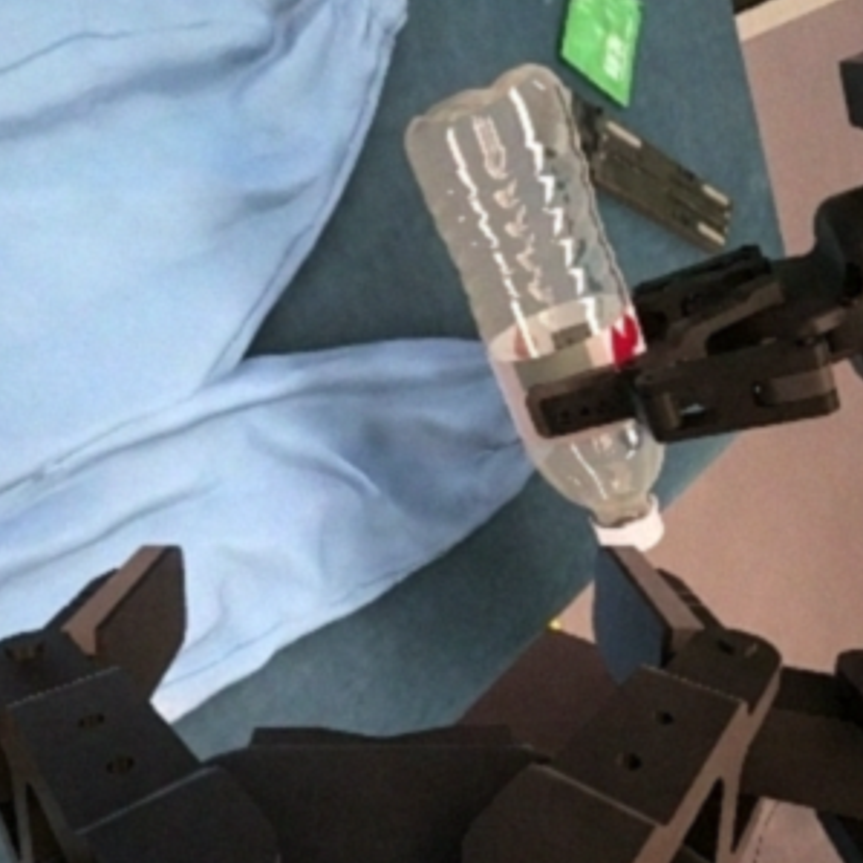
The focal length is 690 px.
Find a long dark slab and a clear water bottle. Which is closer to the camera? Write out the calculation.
Long dark slab: pixel (699, 212), depth ≈ 65.8 cm
Clear water bottle: pixel (518, 139), depth ≈ 24.4 cm
Compare the depths: 24.4 < 65.8
Closer: clear water bottle
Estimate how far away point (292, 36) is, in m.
0.39
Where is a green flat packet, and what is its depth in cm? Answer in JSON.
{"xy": [607, 44], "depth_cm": 58.1}
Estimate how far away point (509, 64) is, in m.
0.53
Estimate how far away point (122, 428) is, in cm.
34.0
